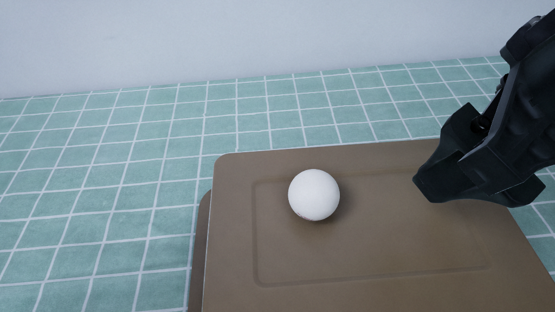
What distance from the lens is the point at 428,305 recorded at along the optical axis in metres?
0.22

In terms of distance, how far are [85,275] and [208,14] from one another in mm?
372

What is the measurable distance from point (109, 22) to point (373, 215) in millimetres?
452

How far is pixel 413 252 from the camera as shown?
250 mm

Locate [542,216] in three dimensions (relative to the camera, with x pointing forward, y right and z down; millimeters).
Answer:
(369, 291, 67)

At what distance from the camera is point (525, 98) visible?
15.7cm

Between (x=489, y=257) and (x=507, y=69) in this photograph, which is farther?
(x=507, y=69)

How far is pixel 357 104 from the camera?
512 mm

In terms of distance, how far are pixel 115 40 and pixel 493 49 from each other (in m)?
0.62

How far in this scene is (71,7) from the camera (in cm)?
46.4

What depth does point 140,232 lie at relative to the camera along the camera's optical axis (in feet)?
1.22

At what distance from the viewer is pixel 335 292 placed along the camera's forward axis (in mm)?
231

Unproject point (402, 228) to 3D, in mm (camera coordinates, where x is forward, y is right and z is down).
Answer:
(264, 98, 57)

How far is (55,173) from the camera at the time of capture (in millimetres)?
437

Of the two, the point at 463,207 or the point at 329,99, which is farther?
the point at 329,99

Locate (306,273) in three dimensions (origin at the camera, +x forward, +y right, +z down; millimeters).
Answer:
(242, 21, 85)

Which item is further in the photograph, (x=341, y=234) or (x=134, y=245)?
(x=134, y=245)

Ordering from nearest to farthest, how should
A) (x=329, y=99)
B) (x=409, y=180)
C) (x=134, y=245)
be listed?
1. (x=409, y=180)
2. (x=134, y=245)
3. (x=329, y=99)

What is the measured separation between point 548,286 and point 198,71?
0.51 metres

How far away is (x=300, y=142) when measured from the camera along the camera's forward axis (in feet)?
1.51

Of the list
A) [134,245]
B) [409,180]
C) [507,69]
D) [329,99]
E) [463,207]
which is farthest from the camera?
[507,69]

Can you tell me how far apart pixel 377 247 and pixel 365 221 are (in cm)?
2.4

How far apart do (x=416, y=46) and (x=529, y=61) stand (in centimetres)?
43.8
